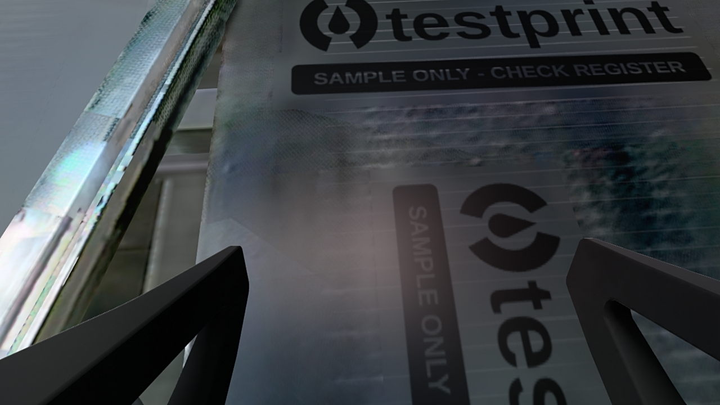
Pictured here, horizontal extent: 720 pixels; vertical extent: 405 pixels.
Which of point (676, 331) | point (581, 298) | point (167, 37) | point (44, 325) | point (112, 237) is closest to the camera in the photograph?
point (676, 331)

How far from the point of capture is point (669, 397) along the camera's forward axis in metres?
0.072

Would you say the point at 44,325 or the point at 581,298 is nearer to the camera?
the point at 581,298

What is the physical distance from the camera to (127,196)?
200mm

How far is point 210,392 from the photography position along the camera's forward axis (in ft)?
0.248

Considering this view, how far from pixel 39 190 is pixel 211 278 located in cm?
17.1

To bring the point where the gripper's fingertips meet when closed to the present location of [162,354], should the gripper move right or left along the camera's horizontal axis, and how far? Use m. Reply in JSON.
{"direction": "left", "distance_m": 0.042}

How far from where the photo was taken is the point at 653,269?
0.068 m

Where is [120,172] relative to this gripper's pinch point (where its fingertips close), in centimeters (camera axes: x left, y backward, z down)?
(13.3, -9.9, -3.0)

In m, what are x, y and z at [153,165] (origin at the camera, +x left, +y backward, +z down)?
(0.117, -0.217, -0.021)

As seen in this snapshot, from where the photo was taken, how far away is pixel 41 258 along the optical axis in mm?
173

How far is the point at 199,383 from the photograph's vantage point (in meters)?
0.076

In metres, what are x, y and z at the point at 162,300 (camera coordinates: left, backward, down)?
(0.031, -0.061, 0.015)

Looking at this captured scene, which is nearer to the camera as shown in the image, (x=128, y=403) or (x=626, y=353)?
(x=128, y=403)

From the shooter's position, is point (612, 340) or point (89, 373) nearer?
point (89, 373)

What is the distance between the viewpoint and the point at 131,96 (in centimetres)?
21.3

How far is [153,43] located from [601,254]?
255mm

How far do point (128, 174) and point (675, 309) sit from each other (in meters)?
0.220

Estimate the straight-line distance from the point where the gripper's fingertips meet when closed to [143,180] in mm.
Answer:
176

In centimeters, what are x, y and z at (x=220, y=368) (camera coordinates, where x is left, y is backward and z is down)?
(2.9, -8.0, 3.4)

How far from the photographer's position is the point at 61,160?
0.194 m

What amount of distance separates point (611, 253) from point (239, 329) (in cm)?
8.4

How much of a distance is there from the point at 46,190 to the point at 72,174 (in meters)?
0.013

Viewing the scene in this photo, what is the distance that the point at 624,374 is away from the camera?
7.6 cm

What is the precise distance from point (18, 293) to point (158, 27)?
0.545ft

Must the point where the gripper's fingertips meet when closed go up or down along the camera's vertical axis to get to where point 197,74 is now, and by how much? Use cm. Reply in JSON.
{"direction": "up", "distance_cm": 9.7}

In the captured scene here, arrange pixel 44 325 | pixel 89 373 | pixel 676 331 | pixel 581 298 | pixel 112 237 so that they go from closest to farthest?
pixel 89 373 → pixel 676 331 → pixel 581 298 → pixel 44 325 → pixel 112 237
